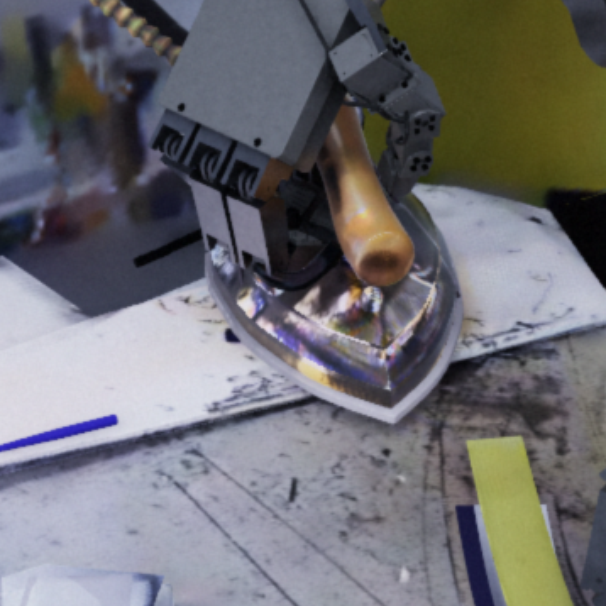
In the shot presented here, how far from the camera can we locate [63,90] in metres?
1.602

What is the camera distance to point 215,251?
1334 mm

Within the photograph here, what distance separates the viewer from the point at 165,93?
3.975ft

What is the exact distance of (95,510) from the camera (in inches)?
45.66

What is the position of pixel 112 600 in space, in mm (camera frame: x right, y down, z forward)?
(-95, 147, 1034)

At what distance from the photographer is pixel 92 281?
1699 millimetres

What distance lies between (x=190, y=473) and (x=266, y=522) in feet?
0.207

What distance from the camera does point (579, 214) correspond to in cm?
182.2

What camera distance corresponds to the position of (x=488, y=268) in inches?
53.35

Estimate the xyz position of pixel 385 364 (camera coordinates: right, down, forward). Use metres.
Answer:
(0.047, 0.036, 1.207)

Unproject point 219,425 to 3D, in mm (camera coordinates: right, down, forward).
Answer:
(-49, 72, 1227)

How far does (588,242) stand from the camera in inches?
71.87

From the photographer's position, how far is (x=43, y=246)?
166.1 cm

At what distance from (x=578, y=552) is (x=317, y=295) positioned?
0.230 m
